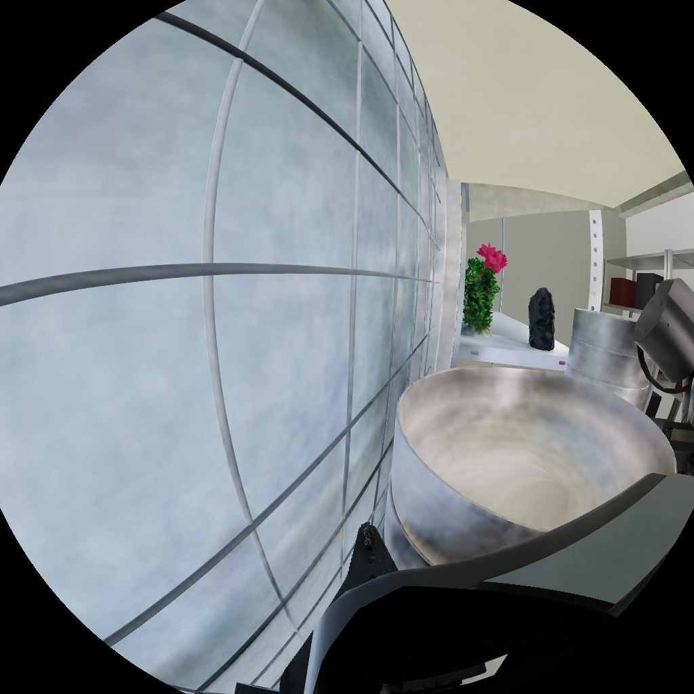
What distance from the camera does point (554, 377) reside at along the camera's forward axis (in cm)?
13.0

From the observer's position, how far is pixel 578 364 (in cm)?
23.2

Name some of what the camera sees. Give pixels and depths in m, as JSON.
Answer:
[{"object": "dark rock ornament", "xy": [545, 329], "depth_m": 0.380}, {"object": "green plastic plant", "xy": [476, 297], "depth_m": 0.469}]

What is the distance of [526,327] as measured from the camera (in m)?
0.661

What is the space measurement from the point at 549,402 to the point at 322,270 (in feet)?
0.525

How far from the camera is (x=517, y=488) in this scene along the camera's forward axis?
10.1cm

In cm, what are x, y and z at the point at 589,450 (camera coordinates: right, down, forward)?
(14.0, 6.0, 9.7)

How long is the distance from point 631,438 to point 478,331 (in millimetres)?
434

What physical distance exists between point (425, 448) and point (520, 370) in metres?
0.081

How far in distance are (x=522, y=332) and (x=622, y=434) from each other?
22.90 inches

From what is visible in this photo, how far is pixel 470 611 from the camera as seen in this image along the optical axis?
0.010m

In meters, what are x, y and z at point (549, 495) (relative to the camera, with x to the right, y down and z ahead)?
(0.102, 0.075, 0.090)

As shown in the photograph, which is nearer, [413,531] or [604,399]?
[413,531]

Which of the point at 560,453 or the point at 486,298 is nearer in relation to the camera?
the point at 560,453

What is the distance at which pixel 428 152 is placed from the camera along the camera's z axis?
0.216 m

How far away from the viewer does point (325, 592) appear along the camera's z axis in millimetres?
116

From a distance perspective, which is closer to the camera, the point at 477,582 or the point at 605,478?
the point at 477,582

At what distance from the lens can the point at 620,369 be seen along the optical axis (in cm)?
17.5
